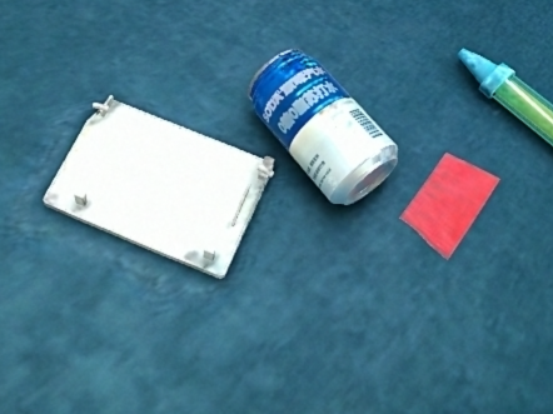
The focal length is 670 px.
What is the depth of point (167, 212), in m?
0.500
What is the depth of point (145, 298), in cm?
47.1
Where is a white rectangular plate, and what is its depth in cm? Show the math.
Position in the image: (147, 200)
Opposite edges: (72, 146), (250, 220)
Size in the image = sqrt((250 - 72)^2 + (220 - 146)^2) = 193 px
Actual size: about 14.9 cm
Distance from the camera = focal length * actual size / size in the image = 670 * 14.9 / 193 = 51.7 cm
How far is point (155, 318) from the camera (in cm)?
46.4
